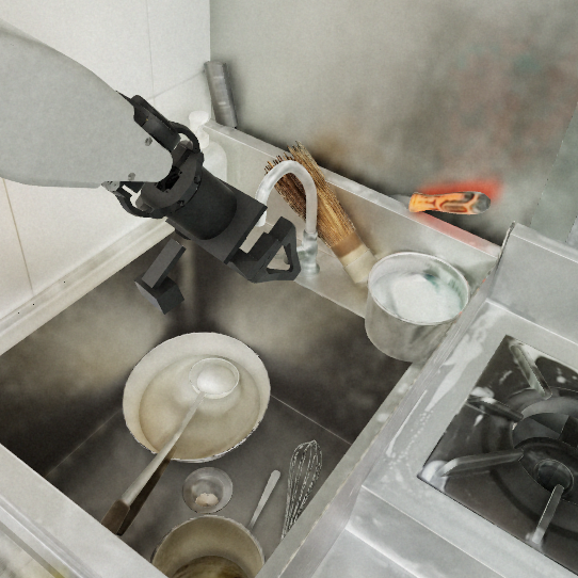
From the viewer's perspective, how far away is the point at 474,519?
2.628 ft

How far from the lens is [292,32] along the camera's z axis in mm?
1059

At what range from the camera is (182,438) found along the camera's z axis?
1299mm

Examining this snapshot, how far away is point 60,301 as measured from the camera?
3.636 feet

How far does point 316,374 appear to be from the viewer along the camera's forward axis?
1.292 metres

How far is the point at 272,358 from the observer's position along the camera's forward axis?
134.9cm

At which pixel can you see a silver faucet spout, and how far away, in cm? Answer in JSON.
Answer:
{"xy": [275, 171], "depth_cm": 96.1}

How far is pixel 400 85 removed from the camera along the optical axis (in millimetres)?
997

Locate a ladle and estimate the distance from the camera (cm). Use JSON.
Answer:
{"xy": [119, 510], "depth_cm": 104.6}

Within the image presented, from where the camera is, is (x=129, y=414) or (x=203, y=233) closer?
(x=203, y=233)

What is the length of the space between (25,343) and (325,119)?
60.2 cm

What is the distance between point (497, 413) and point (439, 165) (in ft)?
1.260

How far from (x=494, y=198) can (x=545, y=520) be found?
18.29 inches

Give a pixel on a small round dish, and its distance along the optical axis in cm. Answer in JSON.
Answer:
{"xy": [204, 484], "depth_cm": 129.9}

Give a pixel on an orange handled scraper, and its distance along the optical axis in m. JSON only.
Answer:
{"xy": [458, 203], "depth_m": 1.012}

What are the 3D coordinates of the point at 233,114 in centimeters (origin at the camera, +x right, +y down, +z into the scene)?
(-10.2, -31.7, 121.3)

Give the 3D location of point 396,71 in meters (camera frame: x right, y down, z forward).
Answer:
(0.160, -0.324, 0.988)

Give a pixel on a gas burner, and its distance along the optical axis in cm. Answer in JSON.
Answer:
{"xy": [502, 493], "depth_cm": 82.8}

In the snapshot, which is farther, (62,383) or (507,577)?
(62,383)

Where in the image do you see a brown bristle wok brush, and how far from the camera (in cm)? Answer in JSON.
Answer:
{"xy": [332, 215], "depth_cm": 112.4}

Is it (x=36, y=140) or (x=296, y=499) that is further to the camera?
(x=296, y=499)

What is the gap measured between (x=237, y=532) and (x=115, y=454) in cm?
33.0

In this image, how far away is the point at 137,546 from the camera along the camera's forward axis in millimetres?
1178
